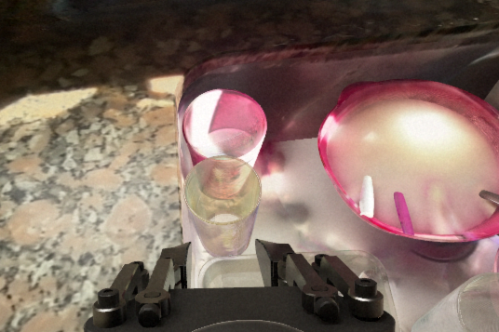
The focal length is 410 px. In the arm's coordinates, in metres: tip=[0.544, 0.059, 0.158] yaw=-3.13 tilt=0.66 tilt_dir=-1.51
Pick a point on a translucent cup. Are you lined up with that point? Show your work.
Translucent cup: pixel (218, 227)
Going straight down, the gripper lands at: (229, 317)
Offset right in the picture ≈ -0.004 m
Offset up in the picture ≈ 0.053 m
Picture right, in the arm's axes = (cos(yaw), sin(yaw)) = (cos(-3.13), sin(-3.13)) = (-1.000, -0.012)
Picture up, in the arm's axes = (-sin(yaw), cos(yaw)) = (0.012, -1.000)
Move = offset right × picture right + offset up × picture up = -0.004 × (-1.000, -0.012) + 0.053 × (0.012, -1.000) = (0.005, -0.053) m
Goal = tip + move = (0.544, 0.059) + (0.005, -0.053) = (0.549, 0.006) m
Length of the move = √(0.005² + (-0.053)²) = 0.053 m
Lined up (within 0.02 m)? 0.053 ≥ 0.02, so no
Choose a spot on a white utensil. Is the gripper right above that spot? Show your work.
White utensil: pixel (365, 204)
Going straight down, the gripper lands at: (229, 317)
Offset right in the picture ≈ 0.135 m
Offset up in the picture ≈ 0.082 m
Picture right, in the arm's axes = (cos(yaw), sin(yaw)) = (cos(-3.13), sin(-3.13)) = (-1.000, -0.012)
Picture up, in the arm's axes = (-sin(yaw), cos(yaw)) = (0.012, -1.000)
Move = offset right × picture right + offset up × picture up = 0.135 × (-1.000, -0.012) + 0.082 × (0.012, -1.000) = (-0.134, -0.084) m
Goal = tip + move = (0.544, 0.059) + (-0.134, -0.084) = (0.410, -0.025) m
Length of the move = √((-0.134)² + (-0.084)²) = 0.158 m
Lined up (within 0.02 m)? 0.158 ≥ 0.02, so no
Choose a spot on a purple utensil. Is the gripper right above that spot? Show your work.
Purple utensil: pixel (403, 215)
Going straight down, the gripper lands at: (229, 317)
Offset right in the picture ≈ 0.168 m
Offset up in the picture ≈ 0.070 m
Picture right, in the arm's axes = (cos(yaw), sin(yaw)) = (cos(-3.13), sin(-3.13)) = (-1.000, -0.012)
Picture up, in the arm's axes = (-sin(yaw), cos(yaw)) = (0.012, -1.000)
Move = offset right × picture right + offset up × picture up = 0.168 × (-1.000, -0.012) + 0.070 × (0.012, -1.000) = (-0.167, -0.072) m
Goal = tip + move = (0.544, 0.059) + (-0.167, -0.072) = (0.377, -0.013) m
Length of the move = √((-0.167)² + (-0.072)²) = 0.182 m
Lined up (within 0.02 m)? 0.182 ≥ 0.02, so no
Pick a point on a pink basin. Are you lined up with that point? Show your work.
Pink basin: pixel (368, 121)
Going straight down, the gripper lands at: (229, 317)
Offset right in the picture ≈ 0.167 m
Offset up in the picture ≈ 0.191 m
Picture right, in the arm's axes = (cos(yaw), sin(yaw)) = (cos(-3.13), sin(-3.13)) = (-1.000, -0.012)
Picture up, in the arm's axes = (-sin(yaw), cos(yaw)) = (0.012, -1.000)
Move = offset right × picture right + offset up × picture up = 0.167 × (-1.000, -0.012) + 0.191 × (0.012, -1.000) = (-0.165, -0.193) m
Goal = tip + move = (0.544, 0.059) + (-0.165, -0.193) = (0.379, -0.134) m
Length of the move = √((-0.165)² + (-0.193)²) = 0.254 m
Lined up (within 0.02 m)? 0.254 ≥ 0.02, so no
